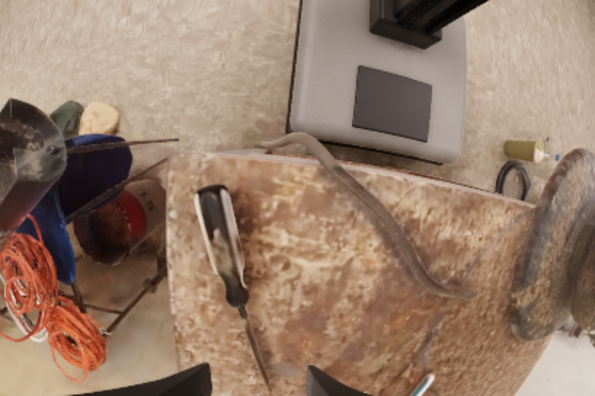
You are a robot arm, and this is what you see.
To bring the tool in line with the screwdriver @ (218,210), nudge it left.
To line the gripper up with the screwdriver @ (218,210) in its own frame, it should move 2cm to the left and 7cm up.
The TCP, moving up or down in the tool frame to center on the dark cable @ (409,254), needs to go 4cm up.
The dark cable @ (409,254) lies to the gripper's right.
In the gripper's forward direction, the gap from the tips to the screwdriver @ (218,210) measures 3cm.
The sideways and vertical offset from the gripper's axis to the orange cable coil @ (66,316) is 31cm to the left and 9cm down.
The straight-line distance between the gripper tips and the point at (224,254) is 6cm.
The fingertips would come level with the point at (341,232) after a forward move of 5cm.
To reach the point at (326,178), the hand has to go right.
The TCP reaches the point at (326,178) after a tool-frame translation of 3cm to the right, 8cm up and 4cm forward.
